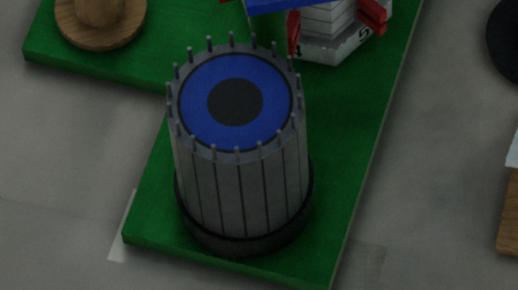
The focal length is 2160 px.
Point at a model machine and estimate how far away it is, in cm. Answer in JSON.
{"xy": [289, 208], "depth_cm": 120.3}
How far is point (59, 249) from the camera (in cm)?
125.1
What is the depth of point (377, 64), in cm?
128.7
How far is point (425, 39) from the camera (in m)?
1.311
